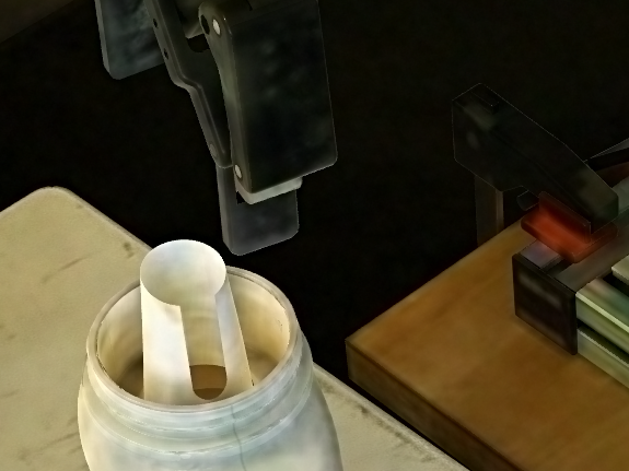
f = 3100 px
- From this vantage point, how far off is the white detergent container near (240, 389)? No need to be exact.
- About 1.0 meters.
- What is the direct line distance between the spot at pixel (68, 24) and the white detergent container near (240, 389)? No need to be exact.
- About 1.9 meters.
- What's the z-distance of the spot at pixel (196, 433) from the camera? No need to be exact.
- About 1.0 meters.
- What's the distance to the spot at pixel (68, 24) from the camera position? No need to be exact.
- About 2.9 meters.
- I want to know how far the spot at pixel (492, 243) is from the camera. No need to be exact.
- About 1.5 meters.
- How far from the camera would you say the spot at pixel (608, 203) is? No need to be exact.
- About 1.4 meters.
